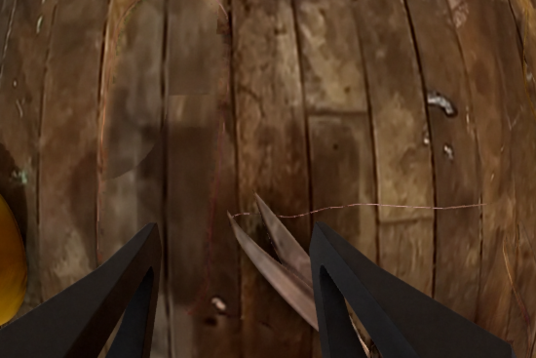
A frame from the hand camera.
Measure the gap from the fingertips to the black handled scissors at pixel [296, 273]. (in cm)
5.5
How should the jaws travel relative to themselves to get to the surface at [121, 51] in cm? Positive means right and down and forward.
(-6.0, -4.1, 9.2)
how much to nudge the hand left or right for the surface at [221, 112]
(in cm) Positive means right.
-0.6
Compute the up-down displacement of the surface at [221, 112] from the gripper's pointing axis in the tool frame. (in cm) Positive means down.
-1.4
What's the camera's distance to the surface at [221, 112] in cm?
16.5
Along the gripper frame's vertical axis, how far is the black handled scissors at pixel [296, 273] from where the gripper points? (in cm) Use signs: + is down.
4.2
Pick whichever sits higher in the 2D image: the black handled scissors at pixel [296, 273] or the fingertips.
the fingertips
